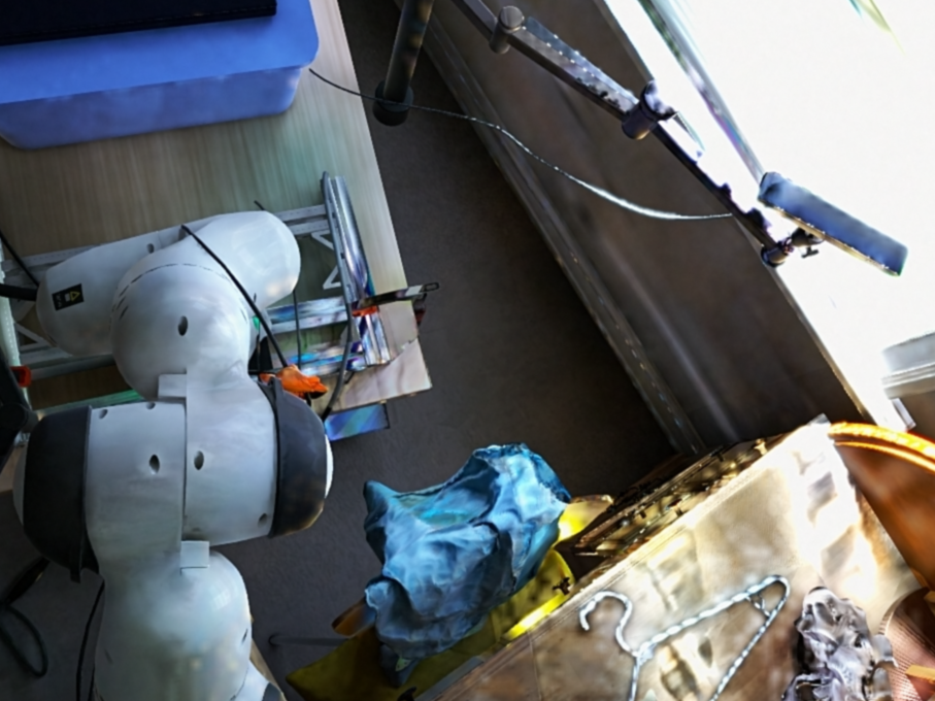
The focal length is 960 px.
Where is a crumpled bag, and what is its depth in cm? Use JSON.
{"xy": [827, 646], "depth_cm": 135.2}
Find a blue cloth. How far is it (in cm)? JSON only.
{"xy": [430, 564], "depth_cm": 125.6}
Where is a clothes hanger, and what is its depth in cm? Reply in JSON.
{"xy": [642, 655], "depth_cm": 134.7}
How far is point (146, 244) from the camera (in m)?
0.95
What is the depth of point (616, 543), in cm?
163.7
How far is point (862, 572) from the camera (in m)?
1.47
